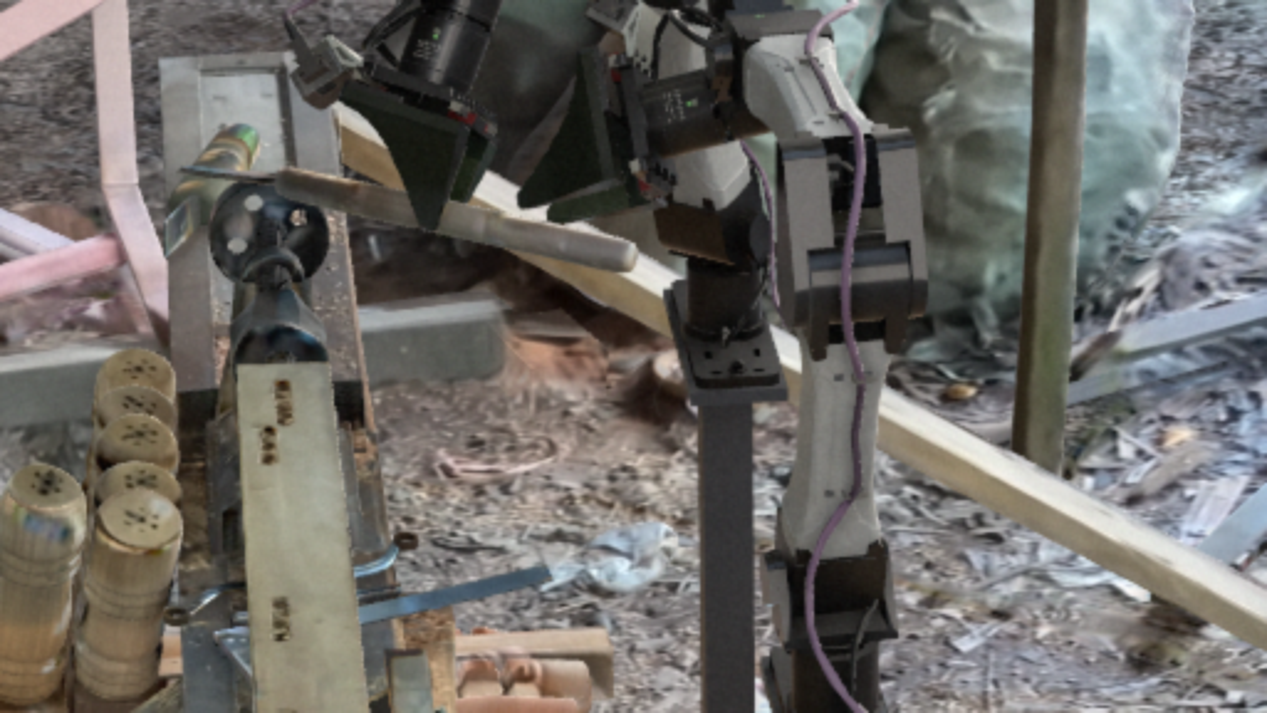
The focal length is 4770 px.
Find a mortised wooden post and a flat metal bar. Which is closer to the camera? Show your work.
Mortised wooden post: pixel (313, 573), depth: about 318.6 cm
Flat metal bar: pixel (503, 585), depth: about 358.5 cm
Depths: 318.6 < 358.5
Answer: mortised wooden post
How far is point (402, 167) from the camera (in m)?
3.489
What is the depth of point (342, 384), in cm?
381.1
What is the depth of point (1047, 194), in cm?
529.8
